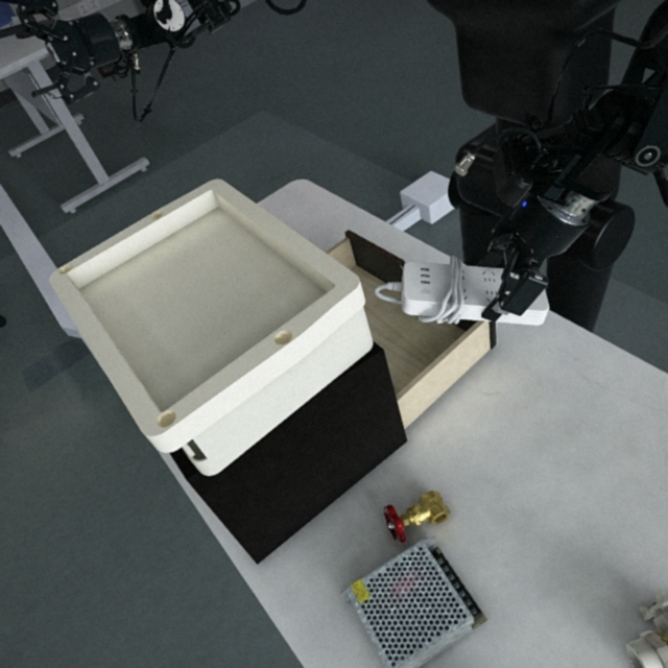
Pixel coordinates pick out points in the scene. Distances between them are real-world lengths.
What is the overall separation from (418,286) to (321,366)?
19.6cm

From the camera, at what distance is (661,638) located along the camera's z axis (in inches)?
22.07

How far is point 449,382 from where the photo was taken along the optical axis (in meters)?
0.84

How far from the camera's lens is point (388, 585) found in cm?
65.4

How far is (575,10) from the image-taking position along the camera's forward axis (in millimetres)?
731

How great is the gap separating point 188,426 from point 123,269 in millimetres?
322

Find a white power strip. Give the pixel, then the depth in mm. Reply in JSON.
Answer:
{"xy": [475, 289], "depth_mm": 749}

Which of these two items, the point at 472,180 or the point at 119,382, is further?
the point at 472,180

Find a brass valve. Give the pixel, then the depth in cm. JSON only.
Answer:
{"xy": [430, 511], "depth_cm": 71.5}

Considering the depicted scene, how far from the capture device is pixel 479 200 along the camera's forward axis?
3.661ft

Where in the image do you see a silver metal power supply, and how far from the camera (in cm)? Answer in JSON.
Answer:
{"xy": [420, 592], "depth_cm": 64.2}

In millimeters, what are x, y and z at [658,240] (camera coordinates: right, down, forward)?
(1108, -319, 1969)

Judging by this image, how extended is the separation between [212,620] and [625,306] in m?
1.51

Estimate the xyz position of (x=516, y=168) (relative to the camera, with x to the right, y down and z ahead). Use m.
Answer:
(0.188, -0.171, 0.594)

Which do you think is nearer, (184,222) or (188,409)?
(188,409)

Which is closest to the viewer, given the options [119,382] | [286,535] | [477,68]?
[119,382]

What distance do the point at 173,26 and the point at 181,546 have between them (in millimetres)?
1296

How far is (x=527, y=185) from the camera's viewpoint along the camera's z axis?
1.927 ft

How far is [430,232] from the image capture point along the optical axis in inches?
89.53

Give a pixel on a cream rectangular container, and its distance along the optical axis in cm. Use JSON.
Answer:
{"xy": [240, 303], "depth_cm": 67.4}

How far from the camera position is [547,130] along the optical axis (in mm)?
955
